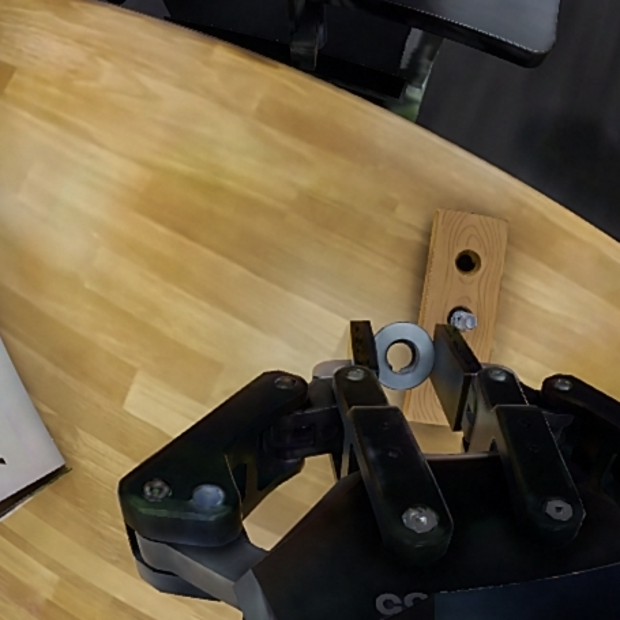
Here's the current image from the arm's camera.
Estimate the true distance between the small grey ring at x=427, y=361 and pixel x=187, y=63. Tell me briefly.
Around 23.3 cm, point to point.

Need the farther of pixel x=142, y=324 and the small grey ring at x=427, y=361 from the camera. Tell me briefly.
pixel x=142, y=324

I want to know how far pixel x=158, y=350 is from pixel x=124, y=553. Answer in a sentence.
They're about 13.9 cm apart.

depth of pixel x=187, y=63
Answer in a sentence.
The depth is 27.2 cm.

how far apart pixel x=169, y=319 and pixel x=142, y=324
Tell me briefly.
Straight line: 1.7 cm.

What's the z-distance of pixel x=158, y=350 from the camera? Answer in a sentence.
Its depth is about 27.4 cm.

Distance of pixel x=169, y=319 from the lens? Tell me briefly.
Estimated at 27.3 cm.

